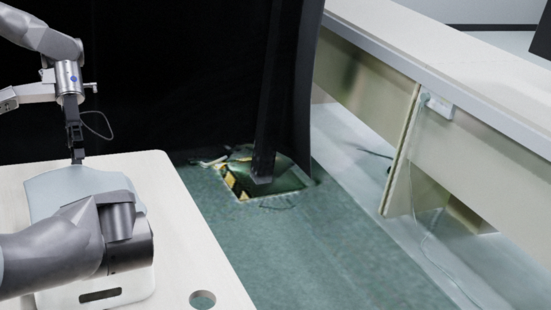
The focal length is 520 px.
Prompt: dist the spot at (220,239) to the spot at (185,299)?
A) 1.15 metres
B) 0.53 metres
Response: A

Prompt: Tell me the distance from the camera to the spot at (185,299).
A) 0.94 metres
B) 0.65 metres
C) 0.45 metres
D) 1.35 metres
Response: A

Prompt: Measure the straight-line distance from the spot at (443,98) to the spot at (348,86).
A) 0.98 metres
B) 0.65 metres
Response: B

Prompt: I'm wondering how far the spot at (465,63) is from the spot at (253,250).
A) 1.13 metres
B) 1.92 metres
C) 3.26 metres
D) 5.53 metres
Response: A

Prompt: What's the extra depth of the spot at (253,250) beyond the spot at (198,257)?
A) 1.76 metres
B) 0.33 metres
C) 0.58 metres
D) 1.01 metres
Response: D

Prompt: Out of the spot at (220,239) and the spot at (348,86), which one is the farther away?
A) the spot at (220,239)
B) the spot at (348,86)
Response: B

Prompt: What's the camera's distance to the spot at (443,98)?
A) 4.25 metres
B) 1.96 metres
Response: B

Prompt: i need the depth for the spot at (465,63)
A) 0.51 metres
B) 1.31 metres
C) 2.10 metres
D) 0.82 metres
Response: C

